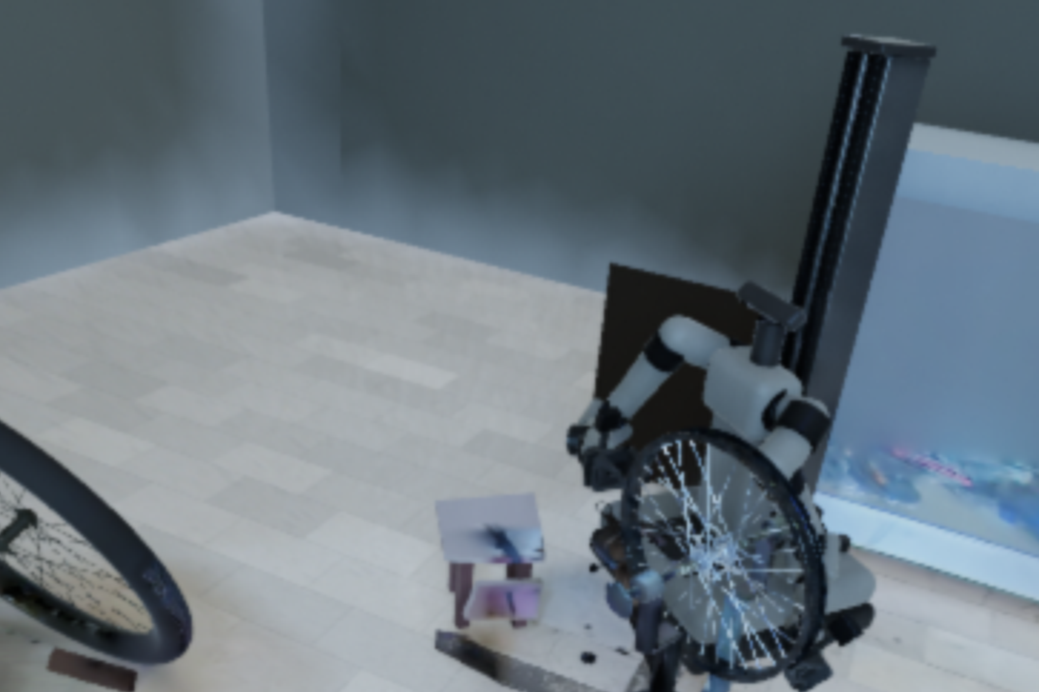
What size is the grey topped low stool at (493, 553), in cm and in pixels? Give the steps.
Actual span ≈ 27.6 cm
Edges: (485, 497), (503, 620)
Span in pixels = √((503 - 485)² + (620 - 497)²) = 124 px
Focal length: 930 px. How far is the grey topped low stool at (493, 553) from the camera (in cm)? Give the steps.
Depth = focal length × actual span / span in pixels = 930 × 27.6 / 124 = 207.0 cm
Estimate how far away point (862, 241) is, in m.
1.760
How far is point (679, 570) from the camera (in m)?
1.456
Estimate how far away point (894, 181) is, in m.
1.721
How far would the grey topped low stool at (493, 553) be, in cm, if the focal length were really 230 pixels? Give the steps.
Depth = focal length × actual span / span in pixels = 230 × 27.6 / 124 = 51.2 cm
